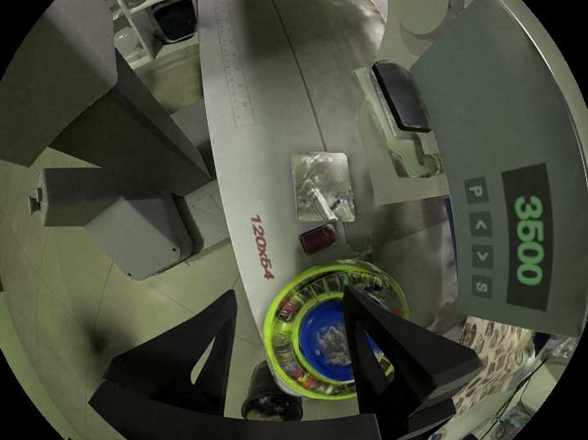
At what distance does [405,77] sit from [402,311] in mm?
209

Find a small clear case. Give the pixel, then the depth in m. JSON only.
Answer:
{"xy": [317, 190], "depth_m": 0.193}

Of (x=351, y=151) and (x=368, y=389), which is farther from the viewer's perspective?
(x=351, y=151)

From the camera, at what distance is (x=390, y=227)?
21.6 cm

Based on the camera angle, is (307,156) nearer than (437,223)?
Yes

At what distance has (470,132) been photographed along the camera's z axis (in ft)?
0.24

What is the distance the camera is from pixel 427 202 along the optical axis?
22.4 cm

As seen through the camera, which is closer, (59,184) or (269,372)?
(59,184)

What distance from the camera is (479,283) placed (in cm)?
8.1

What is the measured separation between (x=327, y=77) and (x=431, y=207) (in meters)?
0.19

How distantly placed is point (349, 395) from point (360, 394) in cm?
16.7

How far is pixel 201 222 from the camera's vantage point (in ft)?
2.16

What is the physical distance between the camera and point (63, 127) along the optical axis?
113 millimetres

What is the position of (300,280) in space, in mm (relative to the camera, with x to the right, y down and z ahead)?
(5, 54, 187)

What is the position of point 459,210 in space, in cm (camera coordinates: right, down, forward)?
(8.7, -0.5, 9.1)

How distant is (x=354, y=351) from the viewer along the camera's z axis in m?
0.09

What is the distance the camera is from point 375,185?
0.675ft

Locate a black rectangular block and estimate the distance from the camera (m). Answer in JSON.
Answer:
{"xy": [401, 123], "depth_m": 0.091}

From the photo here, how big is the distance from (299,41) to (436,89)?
206 mm
